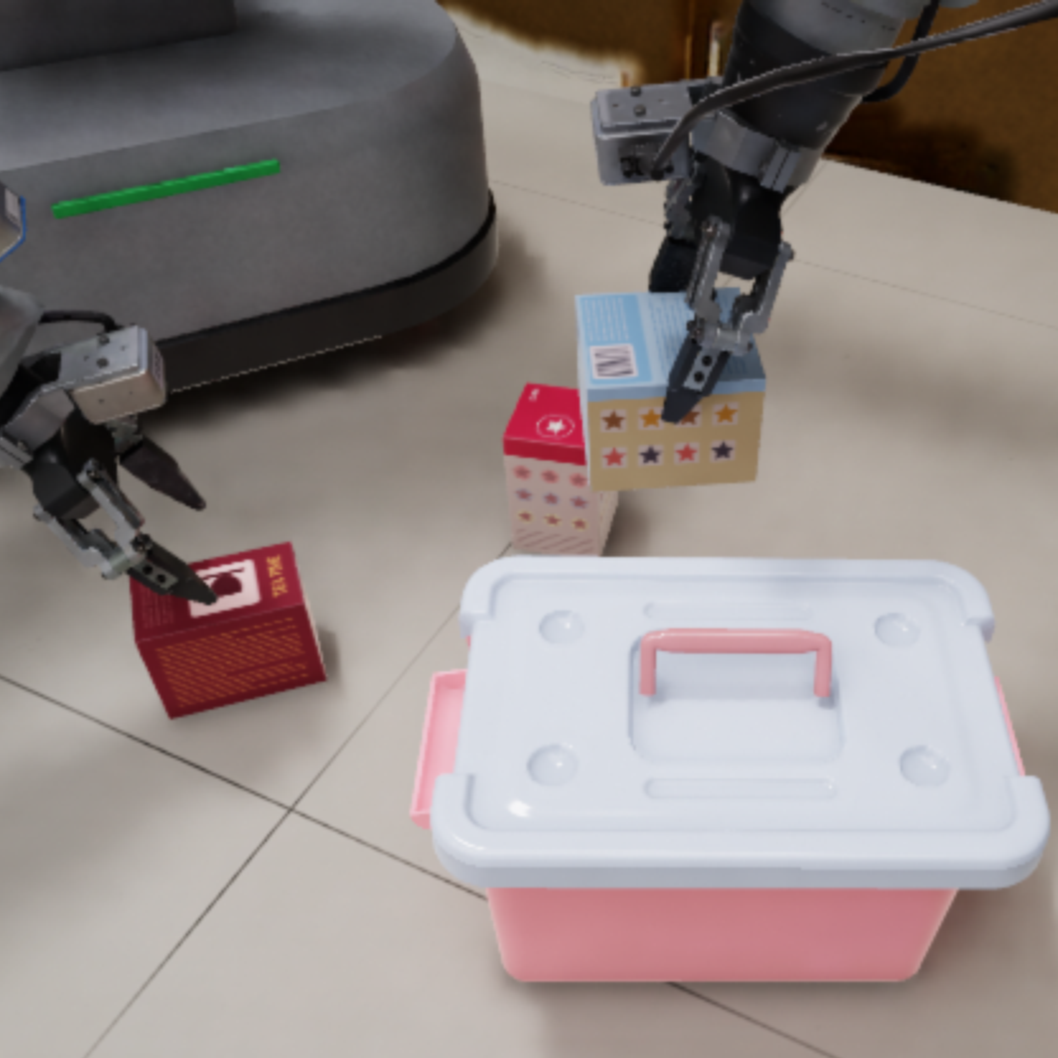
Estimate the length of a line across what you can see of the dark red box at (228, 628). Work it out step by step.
True span ≈ 10.5 cm
Edges: (140, 651), (309, 608)
Apparent span = sqrt((309 - 140)^2 + (651 - 608)^2) = 174 px
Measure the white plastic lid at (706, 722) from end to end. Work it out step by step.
True span ≈ 26.4 cm
Edges: (460, 722), (1006, 722)
Apparent span = 1006 - 460 = 546 px
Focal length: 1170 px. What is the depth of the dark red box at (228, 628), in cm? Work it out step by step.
Distance from the camera = focal length * true span / apparent span = 1170 * 10.5 / 174 = 70.6 cm
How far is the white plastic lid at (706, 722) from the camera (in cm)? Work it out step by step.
Distance from the camera = focal length * true span / apparent span = 1170 * 26.4 / 546 = 56.6 cm
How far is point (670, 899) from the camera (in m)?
0.58
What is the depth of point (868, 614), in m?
0.61
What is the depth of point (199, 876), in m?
0.70
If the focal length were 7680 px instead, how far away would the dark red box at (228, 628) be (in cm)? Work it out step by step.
Distance from the camera = focal length * true span / apparent span = 7680 * 10.5 / 174 = 463.4 cm
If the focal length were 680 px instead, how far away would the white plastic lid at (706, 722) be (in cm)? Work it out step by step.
Distance from the camera = focal length * true span / apparent span = 680 * 26.4 / 546 = 32.9 cm
